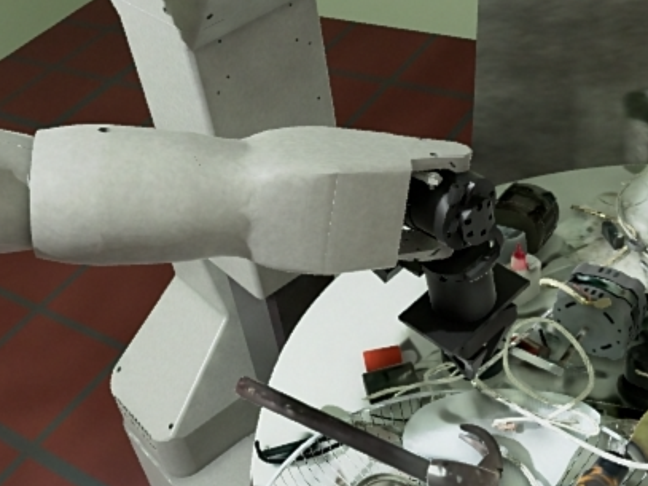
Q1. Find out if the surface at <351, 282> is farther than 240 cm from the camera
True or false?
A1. false

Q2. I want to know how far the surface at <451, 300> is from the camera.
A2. 75.1 cm.

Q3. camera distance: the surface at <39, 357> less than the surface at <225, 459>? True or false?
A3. false

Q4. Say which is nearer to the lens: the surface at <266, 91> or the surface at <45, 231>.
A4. The surface at <45, 231> is closer to the camera.

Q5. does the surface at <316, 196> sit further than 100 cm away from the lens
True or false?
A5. false

